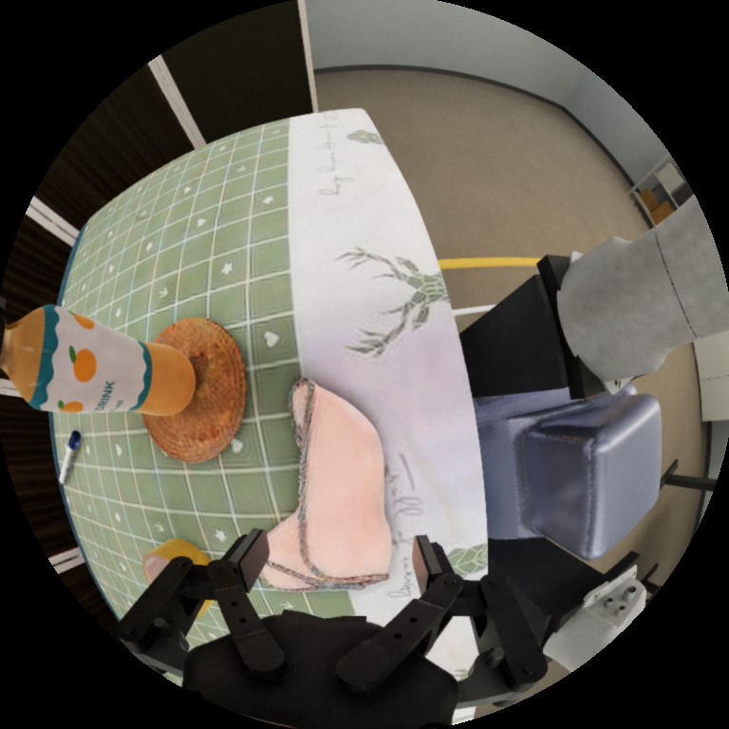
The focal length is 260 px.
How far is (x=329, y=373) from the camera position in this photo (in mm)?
228

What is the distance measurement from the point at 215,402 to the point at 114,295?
0.891 ft

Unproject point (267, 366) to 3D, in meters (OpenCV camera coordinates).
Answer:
(-0.091, 0.002, 0.228)

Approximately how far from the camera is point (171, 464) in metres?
0.210

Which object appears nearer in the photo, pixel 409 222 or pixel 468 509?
pixel 468 509

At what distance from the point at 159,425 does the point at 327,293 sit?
0.763 ft

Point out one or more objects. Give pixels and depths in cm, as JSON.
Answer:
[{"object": "pink cloth", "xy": [345, 457], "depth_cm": 20.1}, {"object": "orange drink bottle", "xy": [91, 367], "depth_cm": 8.7}]

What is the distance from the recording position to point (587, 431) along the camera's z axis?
224 millimetres

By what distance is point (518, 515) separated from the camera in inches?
13.72

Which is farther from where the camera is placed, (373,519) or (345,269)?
(345,269)

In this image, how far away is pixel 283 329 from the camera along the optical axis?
23.4 cm

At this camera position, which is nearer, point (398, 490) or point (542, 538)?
point (398, 490)

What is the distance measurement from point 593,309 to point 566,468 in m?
0.208

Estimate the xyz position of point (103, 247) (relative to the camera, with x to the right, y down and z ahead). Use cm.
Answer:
(-48.4, -21.8, 25.9)

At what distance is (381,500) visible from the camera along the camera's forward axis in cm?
19.6

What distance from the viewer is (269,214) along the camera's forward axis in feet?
0.843

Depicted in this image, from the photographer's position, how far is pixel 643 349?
0.447 feet

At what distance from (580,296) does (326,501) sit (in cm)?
31.7
